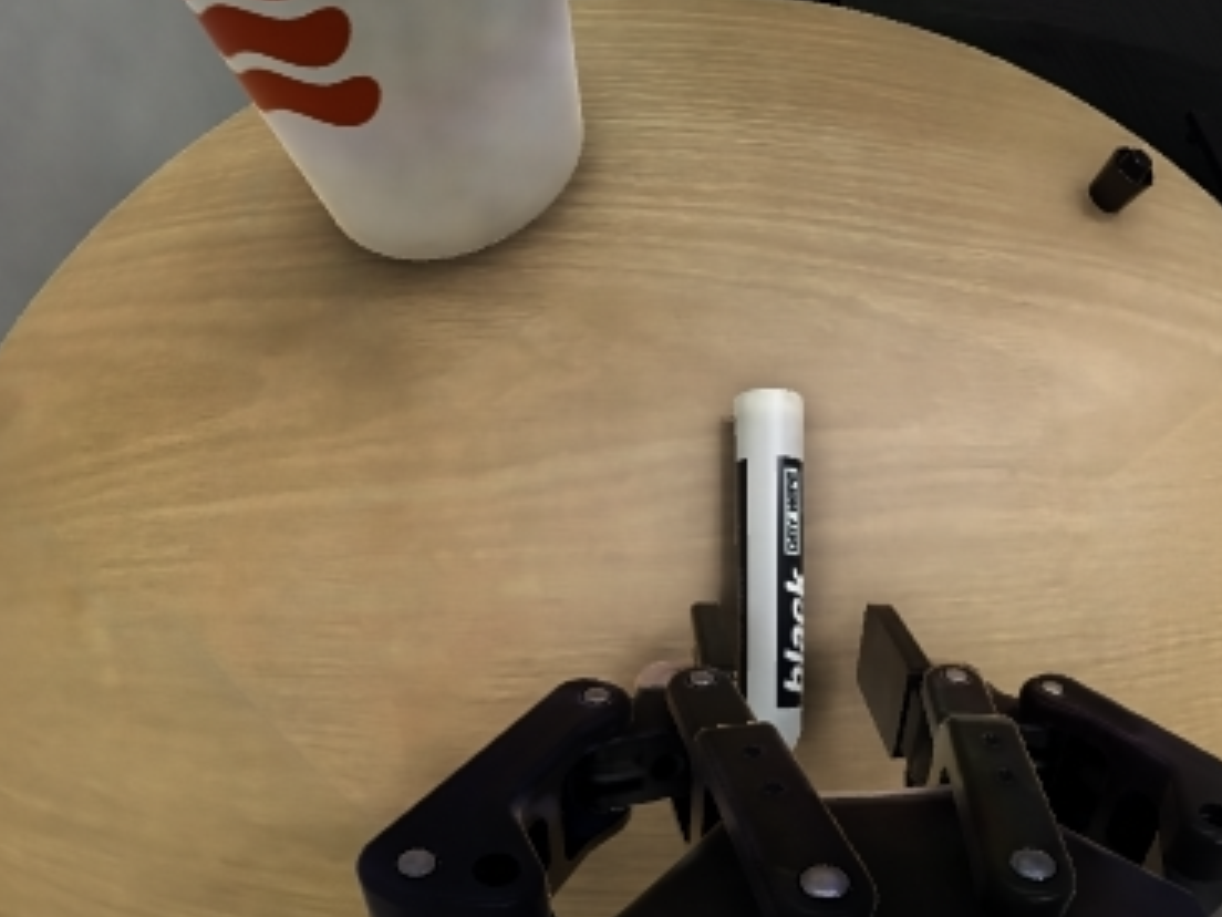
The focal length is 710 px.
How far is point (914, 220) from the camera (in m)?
0.212
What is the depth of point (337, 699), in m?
0.182
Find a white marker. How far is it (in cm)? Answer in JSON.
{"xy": [778, 563], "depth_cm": 17.5}
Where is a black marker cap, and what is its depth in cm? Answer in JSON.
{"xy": [1114, 197], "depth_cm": 20.8}
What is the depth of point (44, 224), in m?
0.354
